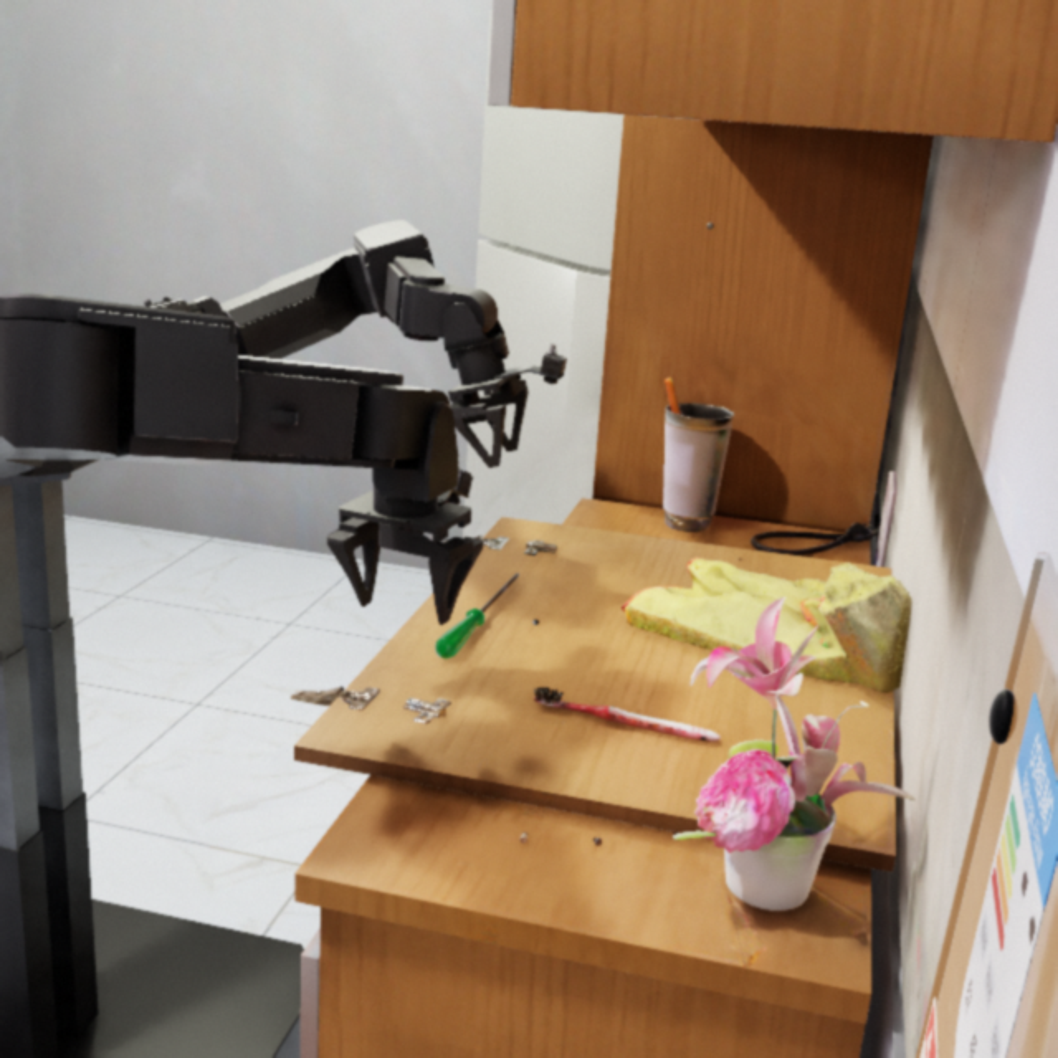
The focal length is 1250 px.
Judging by the image, how wide do you think the white tumbler is (cm)? No need to be exact. Leave out the unit. -> 8
Can you tell how far the black power cord is from the camera (cm)? No need to be exact. Leave out the unit. -> 177
Length of the white tumbler (cm)? No need to be exact. Leave out the unit. -> 19
From where this photo was taken, how far away is the counter door at [311, 967] (cm)? No need to be exact. Leave out the unit. -> 97
